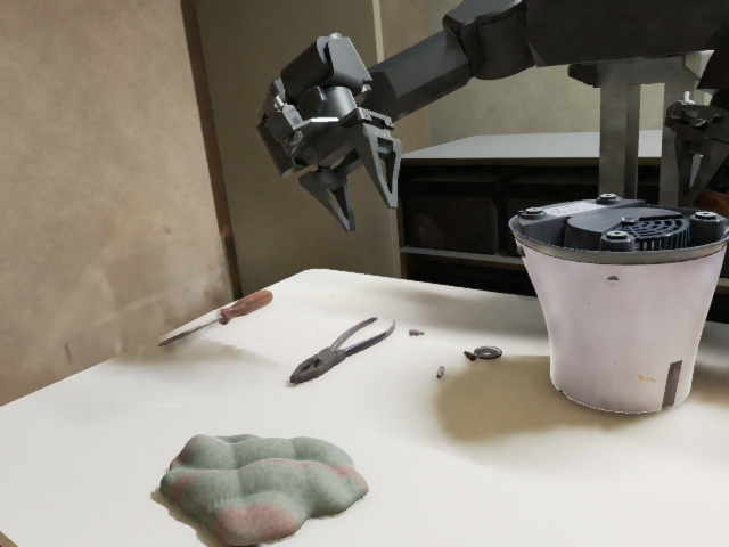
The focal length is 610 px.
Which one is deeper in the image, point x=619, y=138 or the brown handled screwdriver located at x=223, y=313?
Point x=619, y=138
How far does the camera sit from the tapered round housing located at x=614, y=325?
Roughly 492 mm
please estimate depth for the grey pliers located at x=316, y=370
Roughly 638 mm
